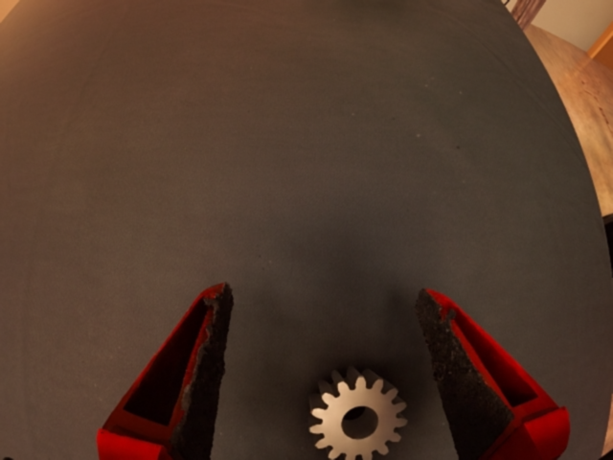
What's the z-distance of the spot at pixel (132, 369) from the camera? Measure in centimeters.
13.0 cm.

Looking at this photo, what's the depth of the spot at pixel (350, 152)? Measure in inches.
6.6 in.

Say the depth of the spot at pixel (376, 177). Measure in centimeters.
16.3 cm.

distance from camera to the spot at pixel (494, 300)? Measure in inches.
5.7 in.

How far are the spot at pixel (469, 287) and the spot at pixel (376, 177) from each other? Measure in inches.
3.2 in.

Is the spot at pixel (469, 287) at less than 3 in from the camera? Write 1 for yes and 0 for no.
0

